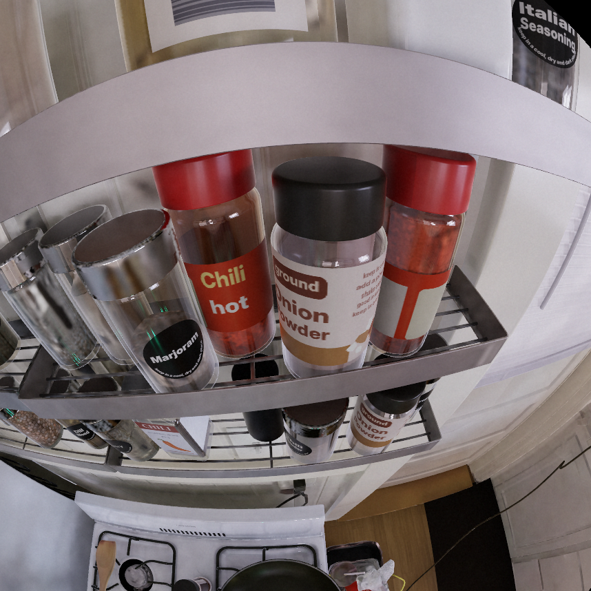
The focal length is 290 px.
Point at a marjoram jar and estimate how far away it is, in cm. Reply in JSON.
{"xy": [162, 319], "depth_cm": 10.6}
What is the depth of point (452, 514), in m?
1.13
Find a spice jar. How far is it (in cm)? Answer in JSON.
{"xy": [331, 314], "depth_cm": 10.7}
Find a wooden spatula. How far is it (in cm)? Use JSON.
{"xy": [109, 555], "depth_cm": 46.9}
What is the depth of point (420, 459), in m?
0.97
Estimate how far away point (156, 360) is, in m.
0.12
